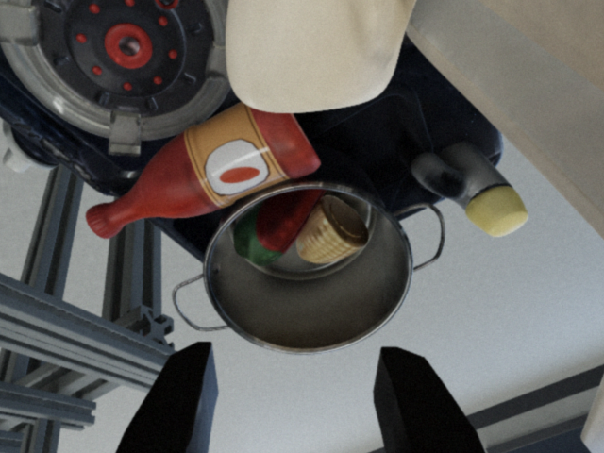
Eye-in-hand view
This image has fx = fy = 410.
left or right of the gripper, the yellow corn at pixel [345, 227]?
right
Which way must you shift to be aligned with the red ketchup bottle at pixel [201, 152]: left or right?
left
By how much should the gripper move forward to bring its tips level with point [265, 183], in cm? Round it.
6
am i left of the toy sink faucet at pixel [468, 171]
Yes
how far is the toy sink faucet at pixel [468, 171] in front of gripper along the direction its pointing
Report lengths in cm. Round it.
10
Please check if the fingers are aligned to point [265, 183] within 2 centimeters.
No
